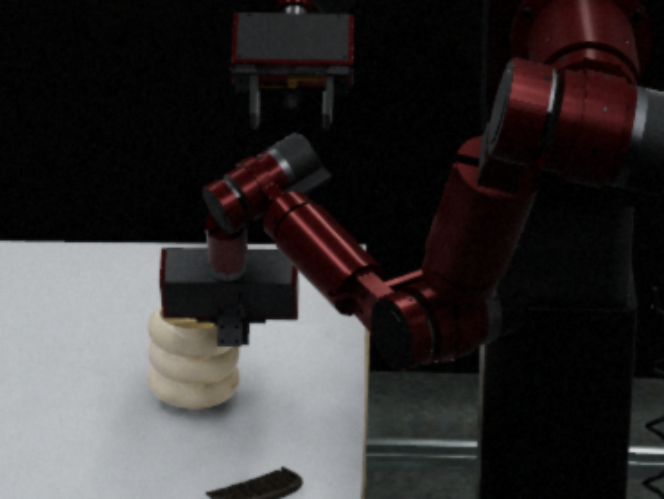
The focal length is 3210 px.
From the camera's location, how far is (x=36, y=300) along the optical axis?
385.8 centimetres

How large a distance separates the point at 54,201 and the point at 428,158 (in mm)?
555

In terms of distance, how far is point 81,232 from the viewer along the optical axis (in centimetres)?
475.4

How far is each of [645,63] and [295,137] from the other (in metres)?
0.388

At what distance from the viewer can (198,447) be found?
11.602 ft

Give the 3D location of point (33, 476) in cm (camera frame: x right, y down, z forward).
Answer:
(-32.3, 24.5, 347.7)

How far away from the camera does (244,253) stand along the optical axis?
11.308ft

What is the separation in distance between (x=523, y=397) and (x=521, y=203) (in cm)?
50.4

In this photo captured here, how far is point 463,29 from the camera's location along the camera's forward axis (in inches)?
184.06

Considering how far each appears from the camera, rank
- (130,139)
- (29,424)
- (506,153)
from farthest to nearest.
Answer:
(130,139) → (29,424) → (506,153)

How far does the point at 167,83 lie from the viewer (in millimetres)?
4694

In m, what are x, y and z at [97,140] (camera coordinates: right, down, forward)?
(-0.342, -0.159, 4.694)

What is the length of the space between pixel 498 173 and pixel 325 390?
65.8cm

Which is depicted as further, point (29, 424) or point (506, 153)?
point (29, 424)

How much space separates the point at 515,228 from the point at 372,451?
1.696 metres

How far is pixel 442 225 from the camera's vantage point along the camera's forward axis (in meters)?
3.134

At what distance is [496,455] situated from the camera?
357.6cm

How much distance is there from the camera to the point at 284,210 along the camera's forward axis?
3.324m

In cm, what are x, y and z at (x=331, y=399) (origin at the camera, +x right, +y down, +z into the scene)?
(-0.1, 17.0, 363.6)

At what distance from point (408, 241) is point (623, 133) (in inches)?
71.52

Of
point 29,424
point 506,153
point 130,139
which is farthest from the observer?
point 130,139
